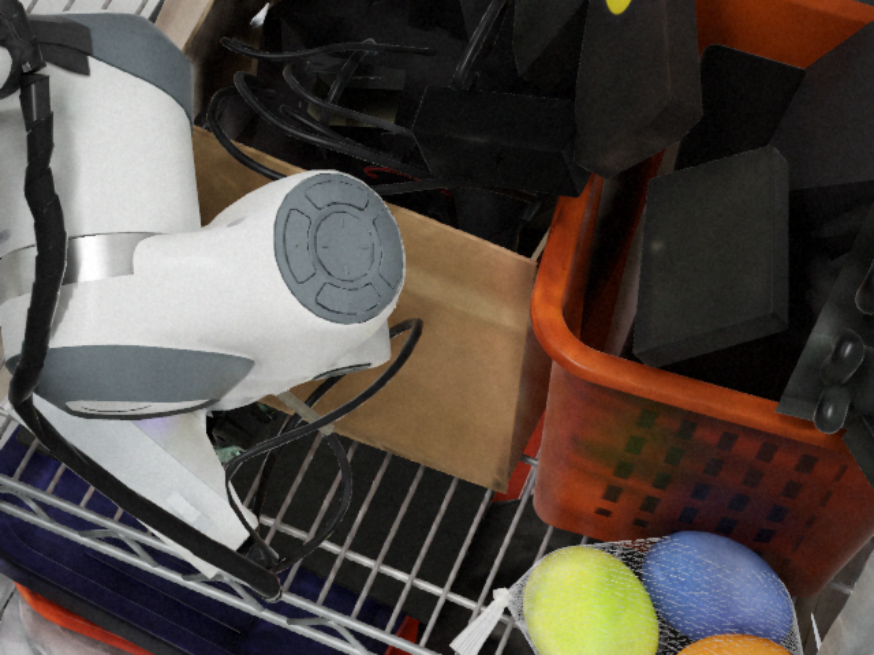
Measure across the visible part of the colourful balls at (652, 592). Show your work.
True size ≈ 15.9 cm
Endpoints: (493, 592), (788, 592)
Size in pixels = 788 - 493 = 295 px
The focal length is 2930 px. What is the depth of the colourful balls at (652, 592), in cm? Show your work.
Distance = focal length · true size / size in pixels = 2930 · 15.9 / 295 = 157.9 cm
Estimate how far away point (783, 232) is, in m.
1.438
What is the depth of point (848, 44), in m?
1.580
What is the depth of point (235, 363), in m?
1.320
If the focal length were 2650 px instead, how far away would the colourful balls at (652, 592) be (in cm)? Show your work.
Distance = focal length · true size / size in pixels = 2650 · 15.9 / 295 = 142.8 cm
